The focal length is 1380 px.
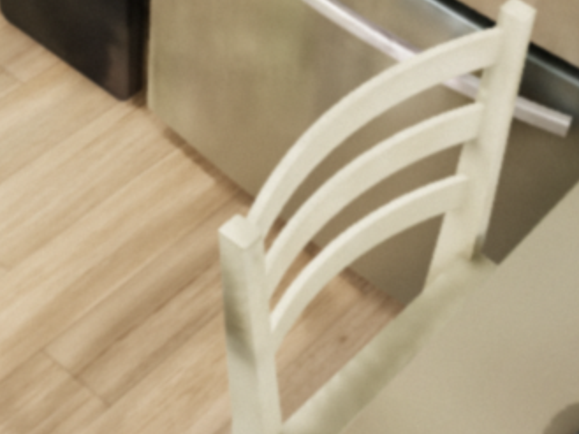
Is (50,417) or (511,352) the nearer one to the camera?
(511,352)

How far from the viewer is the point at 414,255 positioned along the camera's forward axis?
2.160m

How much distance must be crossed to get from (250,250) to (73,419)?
1.056 metres

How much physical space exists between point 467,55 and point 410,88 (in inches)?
2.83

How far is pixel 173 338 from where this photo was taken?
224.7 centimetres

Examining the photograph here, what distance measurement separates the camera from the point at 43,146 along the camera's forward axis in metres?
2.487

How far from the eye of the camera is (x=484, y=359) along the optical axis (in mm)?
1154

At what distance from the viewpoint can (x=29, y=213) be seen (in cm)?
238.6

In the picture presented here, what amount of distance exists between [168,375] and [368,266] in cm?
36.7

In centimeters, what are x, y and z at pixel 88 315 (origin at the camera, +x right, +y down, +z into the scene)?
(-32.4, 16.0, 226.1)

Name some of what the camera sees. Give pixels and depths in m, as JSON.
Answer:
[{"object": "wooden chair", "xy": [254, 339], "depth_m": 1.253}]

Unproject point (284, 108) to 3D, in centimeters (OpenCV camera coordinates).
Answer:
(-0.8, -17.1, 217.1)

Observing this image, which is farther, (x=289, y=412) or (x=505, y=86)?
(x=289, y=412)

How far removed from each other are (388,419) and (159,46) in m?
1.355

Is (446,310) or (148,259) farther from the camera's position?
(148,259)

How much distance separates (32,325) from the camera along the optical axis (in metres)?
2.237

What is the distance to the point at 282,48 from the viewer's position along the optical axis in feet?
6.863

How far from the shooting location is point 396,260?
2197mm
